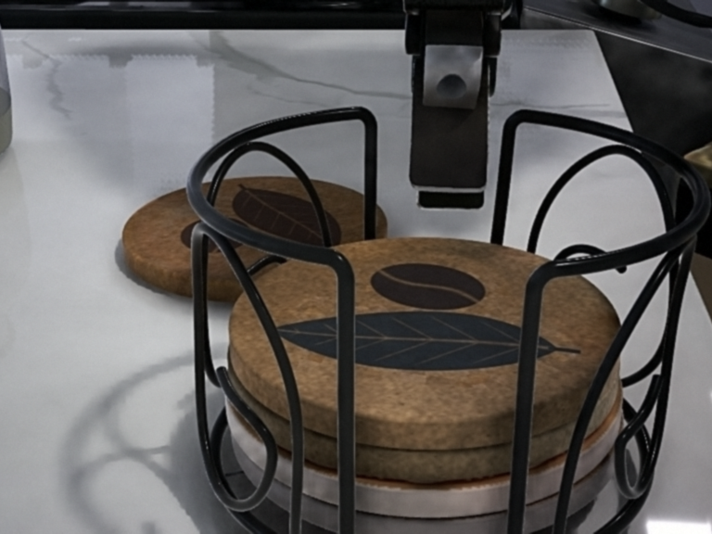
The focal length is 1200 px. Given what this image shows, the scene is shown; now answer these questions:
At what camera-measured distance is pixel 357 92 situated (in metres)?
0.616

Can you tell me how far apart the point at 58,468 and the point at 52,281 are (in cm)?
11.7

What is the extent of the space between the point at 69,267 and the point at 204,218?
0.185 m

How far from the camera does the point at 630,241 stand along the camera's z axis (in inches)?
17.52

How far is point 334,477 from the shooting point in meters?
0.269

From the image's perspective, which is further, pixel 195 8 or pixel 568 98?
pixel 195 8

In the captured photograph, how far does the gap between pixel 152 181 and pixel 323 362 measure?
245 millimetres

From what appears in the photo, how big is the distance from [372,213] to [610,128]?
0.234 feet

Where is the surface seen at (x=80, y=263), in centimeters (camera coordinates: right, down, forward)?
(-10.1, -0.1, 43.3)

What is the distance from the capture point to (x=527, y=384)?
24.5 cm

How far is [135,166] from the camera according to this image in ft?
1.715

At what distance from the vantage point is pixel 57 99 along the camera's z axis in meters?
0.613

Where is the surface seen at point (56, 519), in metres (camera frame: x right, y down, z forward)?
(-0.075, 0.063, 0.297)

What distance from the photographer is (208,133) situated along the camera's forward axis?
1.839 ft

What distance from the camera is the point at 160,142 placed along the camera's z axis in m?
0.551

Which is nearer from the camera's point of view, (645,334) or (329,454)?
(329,454)

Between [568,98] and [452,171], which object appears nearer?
[452,171]
